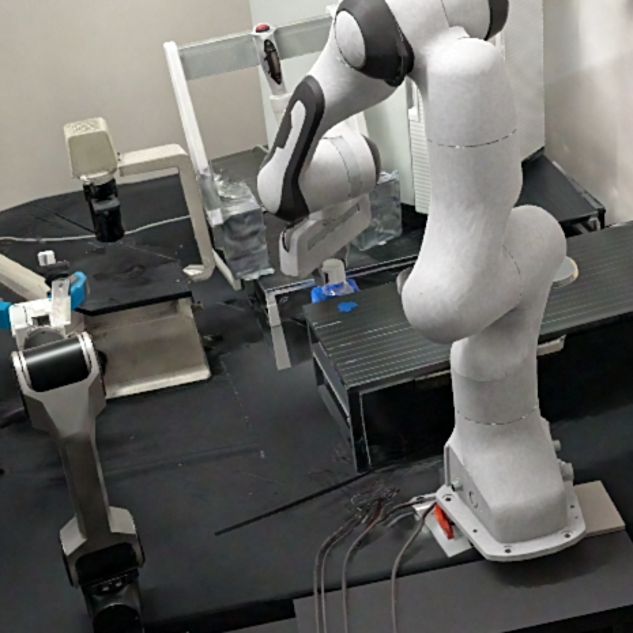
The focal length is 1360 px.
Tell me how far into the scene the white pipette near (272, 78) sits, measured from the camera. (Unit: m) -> 2.09
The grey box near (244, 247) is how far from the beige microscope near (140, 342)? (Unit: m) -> 0.23
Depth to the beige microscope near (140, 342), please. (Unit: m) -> 2.22
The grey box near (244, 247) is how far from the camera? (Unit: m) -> 2.19
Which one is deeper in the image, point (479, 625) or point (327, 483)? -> point (327, 483)
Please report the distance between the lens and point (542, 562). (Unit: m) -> 1.79
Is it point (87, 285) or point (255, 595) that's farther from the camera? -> point (87, 285)
